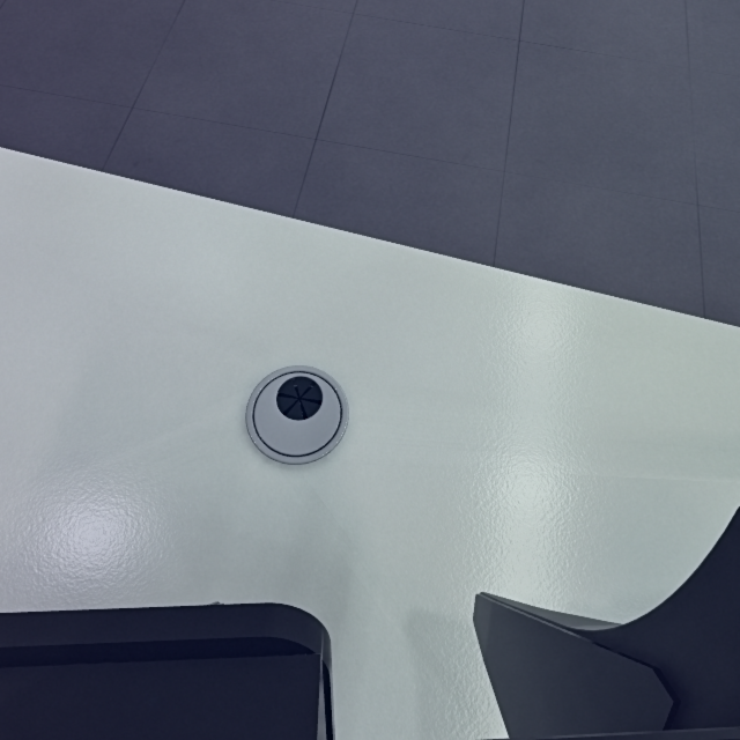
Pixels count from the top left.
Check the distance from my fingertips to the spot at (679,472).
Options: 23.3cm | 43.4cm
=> 23.3cm
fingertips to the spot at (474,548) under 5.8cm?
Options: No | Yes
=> No
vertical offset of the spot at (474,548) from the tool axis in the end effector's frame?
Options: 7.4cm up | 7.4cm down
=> 7.4cm down
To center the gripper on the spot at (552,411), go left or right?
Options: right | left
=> right
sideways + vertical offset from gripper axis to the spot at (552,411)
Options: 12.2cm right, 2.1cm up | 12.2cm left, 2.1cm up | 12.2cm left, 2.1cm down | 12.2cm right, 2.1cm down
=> 12.2cm right, 2.1cm down
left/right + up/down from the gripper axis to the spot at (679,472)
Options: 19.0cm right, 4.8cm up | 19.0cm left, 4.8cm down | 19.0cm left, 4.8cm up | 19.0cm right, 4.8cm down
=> 19.0cm right, 4.8cm down
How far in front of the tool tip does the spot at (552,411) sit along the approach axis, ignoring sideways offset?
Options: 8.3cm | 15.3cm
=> 15.3cm
